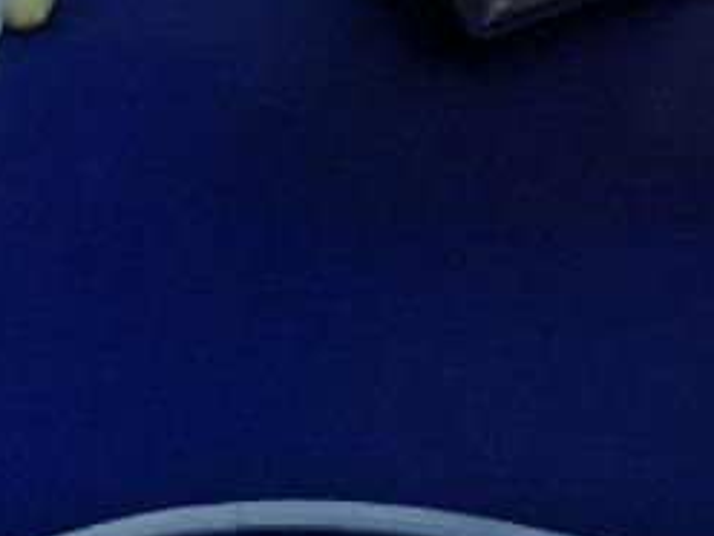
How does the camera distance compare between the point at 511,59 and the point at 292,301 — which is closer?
the point at 292,301

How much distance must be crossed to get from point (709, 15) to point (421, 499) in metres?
0.115

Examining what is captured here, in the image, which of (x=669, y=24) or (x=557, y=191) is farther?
(x=669, y=24)

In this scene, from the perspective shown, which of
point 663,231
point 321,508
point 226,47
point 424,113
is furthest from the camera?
point 226,47

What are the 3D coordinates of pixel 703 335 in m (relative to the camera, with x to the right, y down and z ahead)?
(0.051, 0.010, 0.129)

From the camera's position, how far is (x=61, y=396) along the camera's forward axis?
13.8cm

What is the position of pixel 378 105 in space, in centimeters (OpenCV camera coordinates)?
(0.4, -3.3, 16.9)

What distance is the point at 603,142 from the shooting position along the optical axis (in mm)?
154

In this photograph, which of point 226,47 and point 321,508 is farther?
point 226,47

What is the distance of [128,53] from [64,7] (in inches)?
1.24

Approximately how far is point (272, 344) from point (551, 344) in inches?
1.72

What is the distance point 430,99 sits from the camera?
0.168 metres

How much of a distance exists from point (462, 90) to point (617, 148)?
0.033 meters

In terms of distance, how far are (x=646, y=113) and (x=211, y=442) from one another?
97 mm

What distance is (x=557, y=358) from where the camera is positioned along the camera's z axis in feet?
0.426

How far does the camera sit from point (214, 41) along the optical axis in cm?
19.0

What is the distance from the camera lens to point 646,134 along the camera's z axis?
15.4cm

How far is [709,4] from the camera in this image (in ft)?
0.566

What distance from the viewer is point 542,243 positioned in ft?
0.468

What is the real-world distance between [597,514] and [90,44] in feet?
0.498

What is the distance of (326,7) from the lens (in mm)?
192

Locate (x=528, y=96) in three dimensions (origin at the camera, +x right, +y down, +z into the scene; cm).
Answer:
(3.3, -3.3, 16.4)

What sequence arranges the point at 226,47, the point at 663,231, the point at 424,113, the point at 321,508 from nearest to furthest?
the point at 321,508
the point at 663,231
the point at 424,113
the point at 226,47
